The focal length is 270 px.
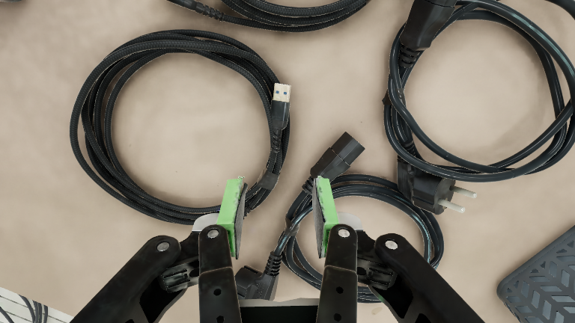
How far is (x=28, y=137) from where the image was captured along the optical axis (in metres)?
0.228

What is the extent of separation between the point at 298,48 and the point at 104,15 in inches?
5.75

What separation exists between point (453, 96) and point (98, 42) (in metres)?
0.289

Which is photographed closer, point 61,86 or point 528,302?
point 61,86

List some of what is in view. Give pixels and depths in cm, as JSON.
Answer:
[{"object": "black coiled power cable", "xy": [345, 145], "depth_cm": 21.8}]

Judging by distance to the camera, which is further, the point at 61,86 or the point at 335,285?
the point at 61,86

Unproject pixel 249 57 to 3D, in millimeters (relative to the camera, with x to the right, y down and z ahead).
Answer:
(-27, -74, 193)

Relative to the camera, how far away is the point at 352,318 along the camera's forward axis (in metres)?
0.080

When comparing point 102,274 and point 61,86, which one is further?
point 102,274

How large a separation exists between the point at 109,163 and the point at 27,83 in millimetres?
86

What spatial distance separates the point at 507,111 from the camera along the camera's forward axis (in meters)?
0.237

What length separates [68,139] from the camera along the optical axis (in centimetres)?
23.0

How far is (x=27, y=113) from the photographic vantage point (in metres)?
0.221

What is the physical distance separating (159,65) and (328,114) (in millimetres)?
141

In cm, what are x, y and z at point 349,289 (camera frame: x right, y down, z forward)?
(2.0, 4.2, 8.8)

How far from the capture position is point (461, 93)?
0.230 metres

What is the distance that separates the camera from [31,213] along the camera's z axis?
25.2 cm

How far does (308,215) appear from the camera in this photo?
0.867 feet
